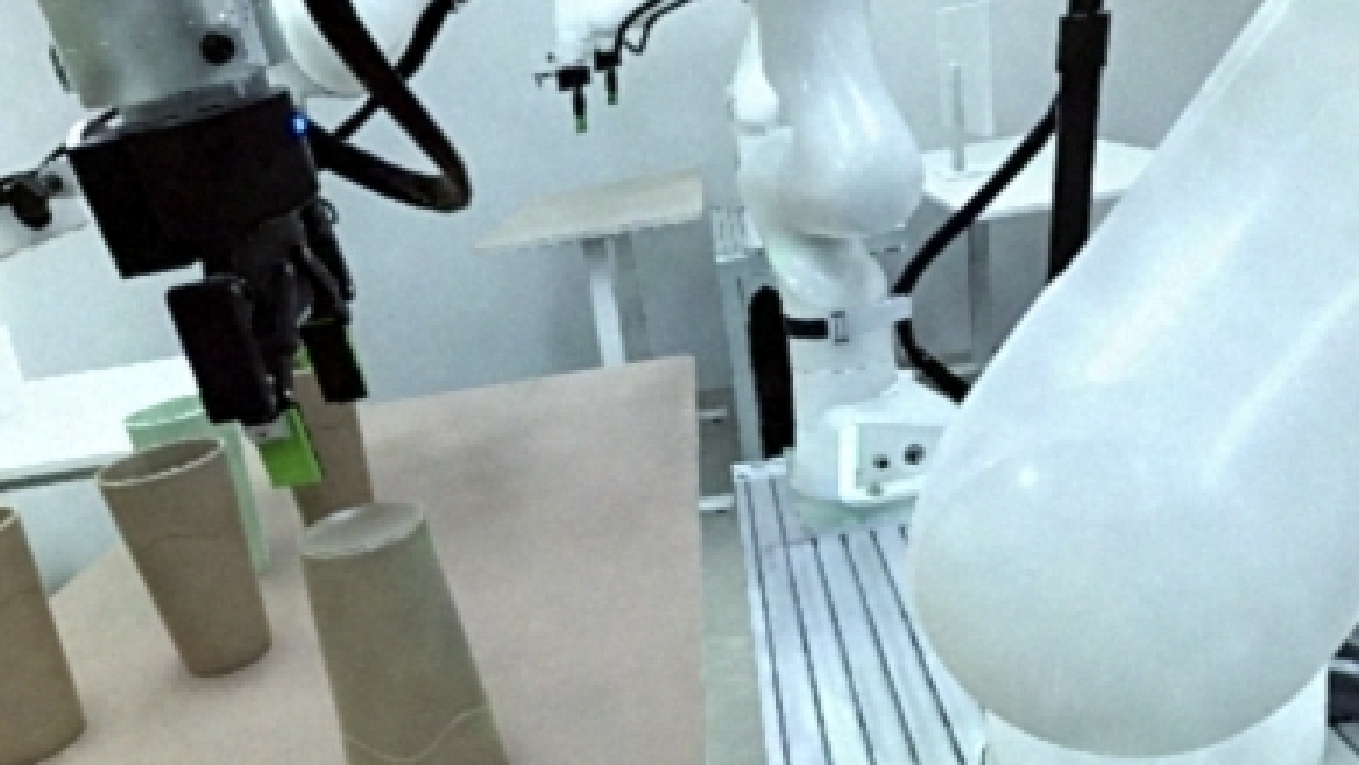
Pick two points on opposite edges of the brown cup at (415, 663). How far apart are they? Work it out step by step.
Real size ≈ 7.5 cm
Edges: (328, 684), (471, 650)
Apparent size = sqrt((471 - 328)^2 + (684 - 650)^2) = 147 px
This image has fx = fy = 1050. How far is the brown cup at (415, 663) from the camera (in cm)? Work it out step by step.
Depth = focal length * real size / apparent size = 1050 * 7.5 / 147 = 53.6 cm
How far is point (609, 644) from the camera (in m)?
0.710
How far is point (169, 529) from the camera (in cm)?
71.5
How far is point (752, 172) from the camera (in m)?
1.133
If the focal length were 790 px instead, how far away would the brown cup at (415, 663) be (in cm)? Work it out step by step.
Depth = focal length * real size / apparent size = 790 * 7.5 / 147 = 40.3 cm
